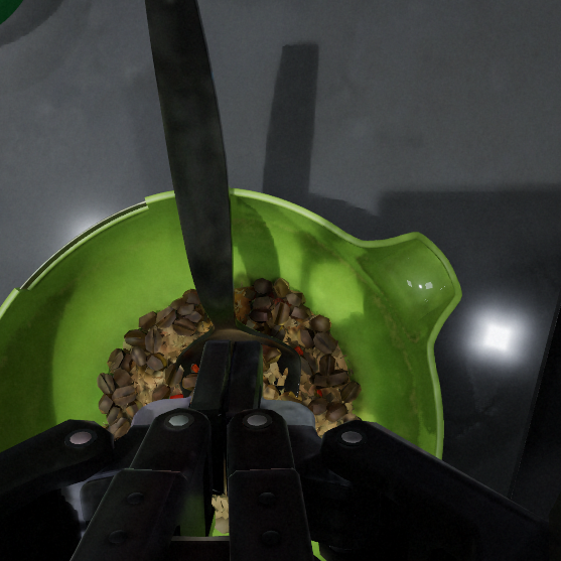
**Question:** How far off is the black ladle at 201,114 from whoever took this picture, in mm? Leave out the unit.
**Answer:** 269

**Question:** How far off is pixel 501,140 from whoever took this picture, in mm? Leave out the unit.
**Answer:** 374

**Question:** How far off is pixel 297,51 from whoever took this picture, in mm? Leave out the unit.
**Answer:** 381

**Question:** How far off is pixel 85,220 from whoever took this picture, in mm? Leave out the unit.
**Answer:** 382

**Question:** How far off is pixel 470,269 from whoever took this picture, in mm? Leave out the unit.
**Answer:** 372

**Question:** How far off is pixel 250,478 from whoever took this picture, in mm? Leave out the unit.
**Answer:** 118

